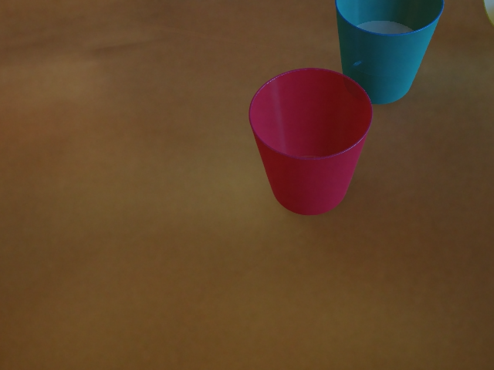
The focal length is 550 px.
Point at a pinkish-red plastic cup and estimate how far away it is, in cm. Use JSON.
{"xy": [314, 176], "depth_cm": 34.5}
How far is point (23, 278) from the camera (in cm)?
39.5
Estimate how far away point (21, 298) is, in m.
0.386
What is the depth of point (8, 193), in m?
0.441
